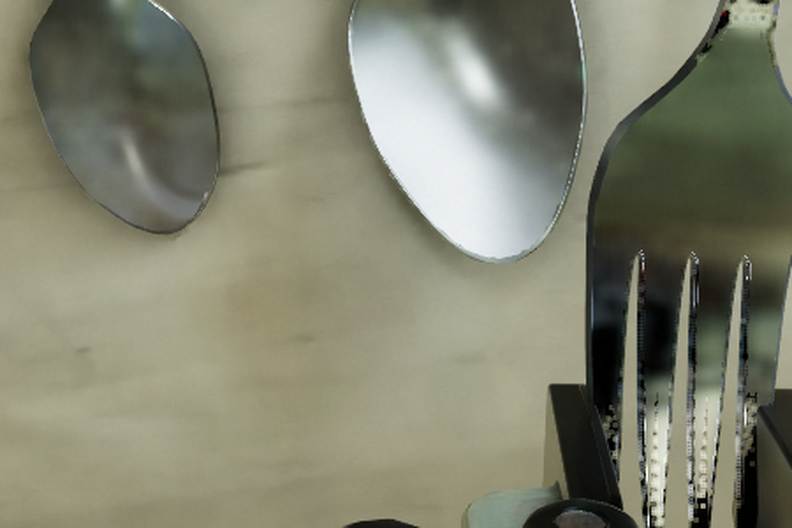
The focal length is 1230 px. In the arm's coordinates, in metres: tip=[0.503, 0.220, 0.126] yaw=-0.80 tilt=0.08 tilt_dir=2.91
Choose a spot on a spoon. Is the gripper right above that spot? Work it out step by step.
Spoon: at (511, 69)
Going straight down, the gripper lands at: (623, 253)
Offset right in the picture ≈ -0.023 m
Offset up in the picture ≈ 0.038 m
Picture right, in the arm's axes = (cos(yaw), sin(yaw)) = (cos(-0.80), sin(-0.80)) = (0.697, -0.717)
Picture up, in the arm's axes = (-sin(yaw), cos(yaw)) = (0.717, 0.697)
Move = offset right × picture right + offset up × picture up = -0.023 × (0.697, -0.717) + 0.038 × (0.717, 0.697) = (0.011, 0.043) m
Target = tip + move = (0.503, 0.220) + (0.011, 0.043) = (0.514, 0.263) m
Length of the move = √(0.011² + 0.043²) = 0.044 m
Lined up (within 0.02 m)? 0.044 ≥ 0.02, so no
